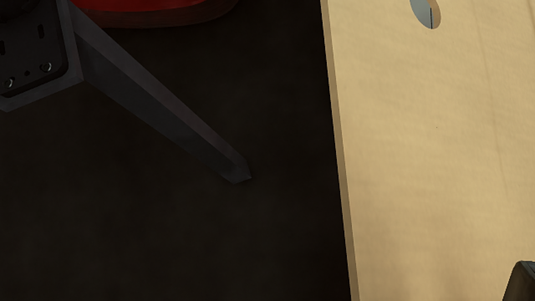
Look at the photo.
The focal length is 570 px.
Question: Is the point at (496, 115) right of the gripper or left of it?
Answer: Right.

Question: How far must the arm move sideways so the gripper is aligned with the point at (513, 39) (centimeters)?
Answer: Right 8.9 centimeters.

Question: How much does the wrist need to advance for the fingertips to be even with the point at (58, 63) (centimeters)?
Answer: 39.9 centimeters.

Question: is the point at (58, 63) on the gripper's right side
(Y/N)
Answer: N.

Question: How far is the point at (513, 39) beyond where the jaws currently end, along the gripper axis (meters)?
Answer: 0.108 meters.

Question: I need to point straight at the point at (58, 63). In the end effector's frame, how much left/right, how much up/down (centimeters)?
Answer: Left 16.4 centimeters; down 12.4 centimeters.

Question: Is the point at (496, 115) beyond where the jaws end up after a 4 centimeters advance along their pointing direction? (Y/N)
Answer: Y.

